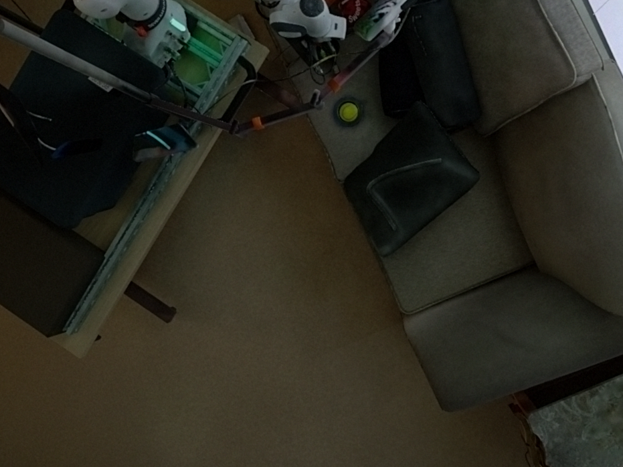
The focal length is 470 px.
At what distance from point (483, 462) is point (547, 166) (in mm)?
1438

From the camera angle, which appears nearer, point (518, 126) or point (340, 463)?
point (518, 126)

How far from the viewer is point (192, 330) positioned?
2.306 m

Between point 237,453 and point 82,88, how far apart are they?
1.727 m

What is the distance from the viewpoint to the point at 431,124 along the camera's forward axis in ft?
5.006

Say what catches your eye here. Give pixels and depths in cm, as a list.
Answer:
- black cushion [427, 39]: 145.3 cm
- black pillow [429, 158]: 151.8 cm

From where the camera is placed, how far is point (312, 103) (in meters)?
1.112

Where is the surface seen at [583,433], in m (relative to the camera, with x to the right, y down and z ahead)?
(0.904, 0.666, 1.490)

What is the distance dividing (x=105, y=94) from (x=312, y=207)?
3.407 feet

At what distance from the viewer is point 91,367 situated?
2.396 metres

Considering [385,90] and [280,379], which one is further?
[280,379]

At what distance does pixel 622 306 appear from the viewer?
126.3 cm

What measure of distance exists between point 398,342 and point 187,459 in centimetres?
116.6

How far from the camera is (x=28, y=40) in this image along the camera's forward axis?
85.7cm

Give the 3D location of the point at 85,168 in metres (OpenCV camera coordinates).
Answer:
(-0.626, -0.182, 1.388)

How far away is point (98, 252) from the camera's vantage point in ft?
5.113

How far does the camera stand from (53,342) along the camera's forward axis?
2426 mm
